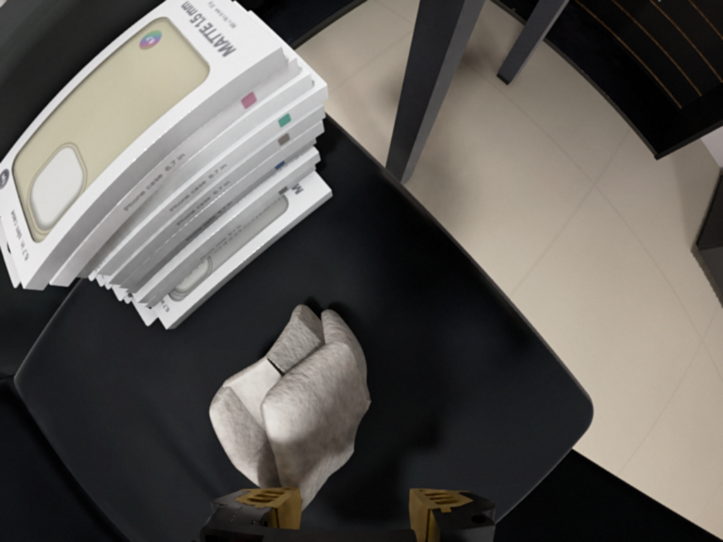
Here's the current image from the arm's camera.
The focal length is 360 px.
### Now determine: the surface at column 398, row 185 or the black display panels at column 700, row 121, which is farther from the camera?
the black display panels at column 700, row 121

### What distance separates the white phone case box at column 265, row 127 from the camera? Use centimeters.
approximately 18.2 cm

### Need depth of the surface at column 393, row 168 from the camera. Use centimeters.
approximately 65.8 cm

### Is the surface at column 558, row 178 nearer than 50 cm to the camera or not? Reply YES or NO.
NO

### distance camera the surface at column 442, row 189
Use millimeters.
approximately 757 mm

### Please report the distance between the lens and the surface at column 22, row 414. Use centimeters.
approximately 25.1 cm

